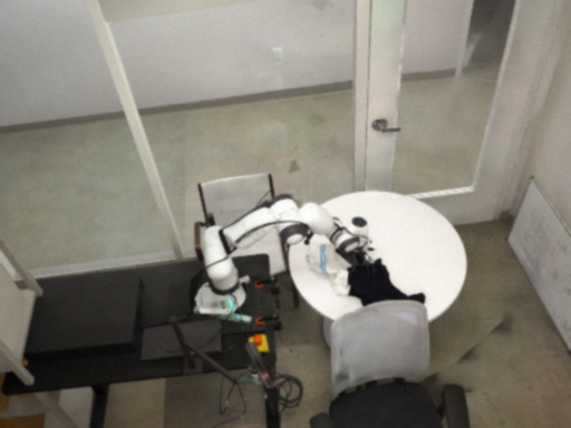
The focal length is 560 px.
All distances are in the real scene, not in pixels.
Going straight from the spot at pixel column 554, row 394 to the spot at pixel column 449, row 338 covers 0.61 meters.
Going straight from the spot at pixel column 48, row 386 to the spot at pixel column 254, row 226 covers 1.15 meters.
Going straight from the spot at pixel column 238, row 362 to the spot at pixel column 264, row 259 covers 0.56 meters.
The camera's distance to the spot at pixel column 48, row 386 comes out to 2.40 meters.
Out of the spot at pixel column 449, row 338 and the spot at pixel column 264, row 259, the one further from the camera is the spot at pixel column 449, row 338.
From where the picture was taken, the spot at pixel column 560, row 119 is about 3.03 meters away.
